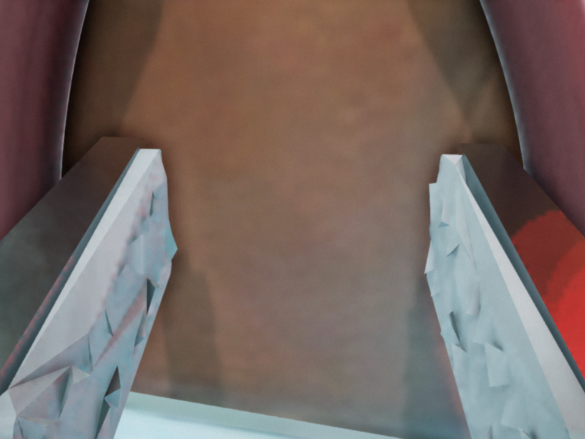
Where along the depth axis is the spot at <551, 161>, counting from the camera? -> 7.0 cm
Pick the farther one: the spot at <17, 316> or the spot at <11, 92>. -> the spot at <11, 92>
How far away does the spot at <577, 236> sit from the point where this was shot? -> 5.1 cm
